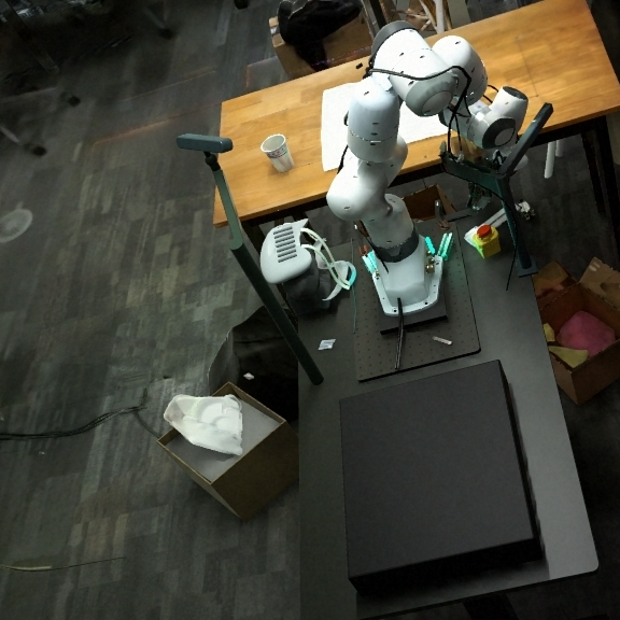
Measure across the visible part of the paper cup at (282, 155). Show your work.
Physical size ≈ 10.8 cm
Edge pixels: (268, 137), (291, 167)
Apparent size = √((291 - 268)² + (167 - 137)²) = 38 px
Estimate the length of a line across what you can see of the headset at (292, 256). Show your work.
Physical size ≈ 23.5 cm
Edge pixels: (269, 233), (332, 298)
Apparent size = √((332 - 269)² + (298 - 233)²) = 91 px
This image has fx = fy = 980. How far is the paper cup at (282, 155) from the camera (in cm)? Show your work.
Distance from the camera = focal length · physical size / apparent size = 980 · 10.8 / 38 = 278.5 cm
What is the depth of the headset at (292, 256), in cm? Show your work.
Distance from the camera = focal length · physical size / apparent size = 980 · 23.5 / 91 = 253.1 cm
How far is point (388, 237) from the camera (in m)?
2.346
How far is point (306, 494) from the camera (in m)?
2.202
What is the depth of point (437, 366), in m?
2.322
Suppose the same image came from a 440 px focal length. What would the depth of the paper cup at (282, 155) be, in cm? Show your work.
Distance from the camera = focal length · physical size / apparent size = 440 · 10.8 / 38 = 125.1 cm
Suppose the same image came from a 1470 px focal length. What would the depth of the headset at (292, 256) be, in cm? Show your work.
Distance from the camera = focal length · physical size / apparent size = 1470 · 23.5 / 91 = 379.6 cm
